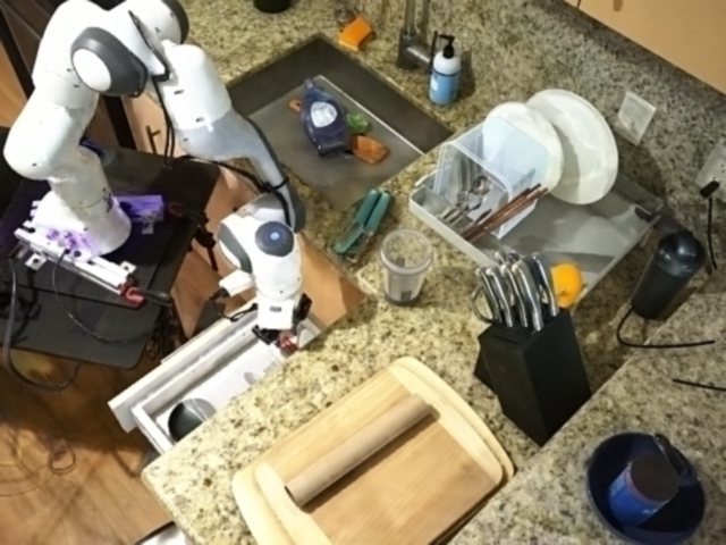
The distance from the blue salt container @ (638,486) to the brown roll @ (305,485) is 52 centimeters.
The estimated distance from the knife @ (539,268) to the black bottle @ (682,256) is 32 centimeters.
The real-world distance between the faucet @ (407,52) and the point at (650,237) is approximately 75 centimeters.
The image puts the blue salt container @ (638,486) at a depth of 106 centimeters.
